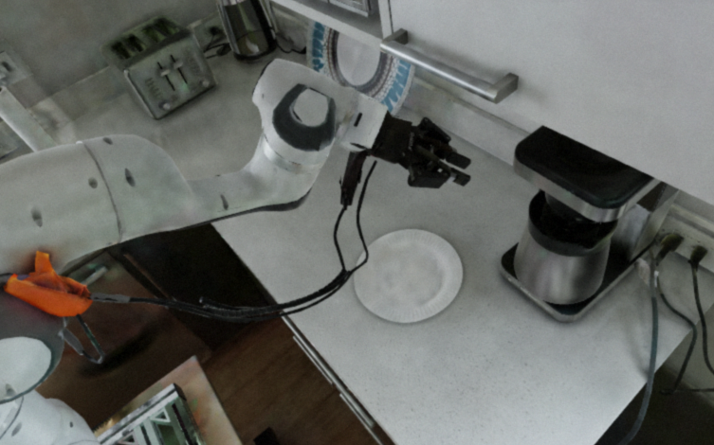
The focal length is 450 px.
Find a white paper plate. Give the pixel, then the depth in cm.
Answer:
[384,283], 95.8 cm

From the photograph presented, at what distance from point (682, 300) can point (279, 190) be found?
0.75 meters

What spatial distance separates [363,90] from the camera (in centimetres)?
121.4

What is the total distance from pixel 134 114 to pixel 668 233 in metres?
1.58

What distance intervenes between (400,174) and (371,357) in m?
0.48

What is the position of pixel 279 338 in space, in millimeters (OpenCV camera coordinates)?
(-335, 500, 1946)

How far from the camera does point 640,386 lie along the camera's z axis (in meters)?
0.75

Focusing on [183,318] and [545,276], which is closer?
[545,276]

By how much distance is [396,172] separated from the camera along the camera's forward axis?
3.803ft

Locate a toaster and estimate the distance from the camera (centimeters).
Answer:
[152, 68], 139.1 centimeters

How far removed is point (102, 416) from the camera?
1.60 m

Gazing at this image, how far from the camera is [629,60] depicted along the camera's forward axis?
0.35 meters

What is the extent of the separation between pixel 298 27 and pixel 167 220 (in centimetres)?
125.2

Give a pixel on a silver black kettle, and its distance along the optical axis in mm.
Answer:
[247, 12], 1501 mm

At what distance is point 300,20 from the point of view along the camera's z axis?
1550 millimetres

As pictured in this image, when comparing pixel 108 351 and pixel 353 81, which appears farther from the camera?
pixel 108 351

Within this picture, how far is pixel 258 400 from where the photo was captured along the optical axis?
179.3cm

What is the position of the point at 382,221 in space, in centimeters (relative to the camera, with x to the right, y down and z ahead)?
(6.0, -0.3, 106.8)

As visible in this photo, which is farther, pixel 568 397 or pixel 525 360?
pixel 525 360

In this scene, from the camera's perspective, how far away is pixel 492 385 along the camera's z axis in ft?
2.60
